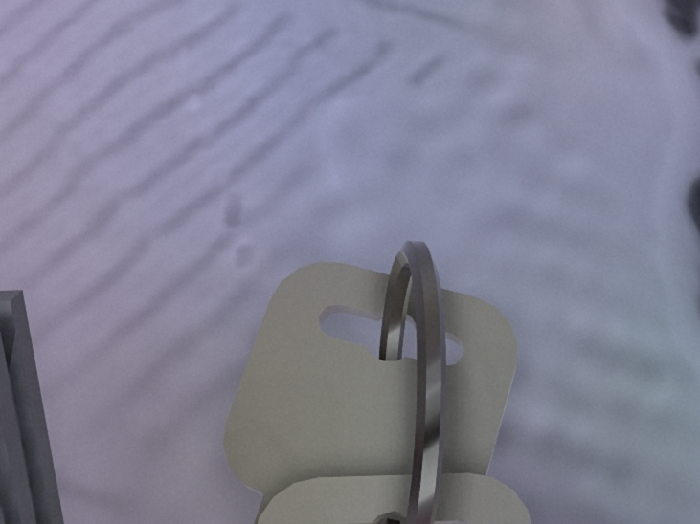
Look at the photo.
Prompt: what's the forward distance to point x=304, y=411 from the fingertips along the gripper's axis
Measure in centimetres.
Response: 2 cm

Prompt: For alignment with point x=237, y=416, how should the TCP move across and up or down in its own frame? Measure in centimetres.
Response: 2 cm to the left / 1 cm down

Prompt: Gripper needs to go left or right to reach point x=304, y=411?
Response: Left

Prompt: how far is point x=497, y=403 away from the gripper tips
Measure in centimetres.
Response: 2 cm

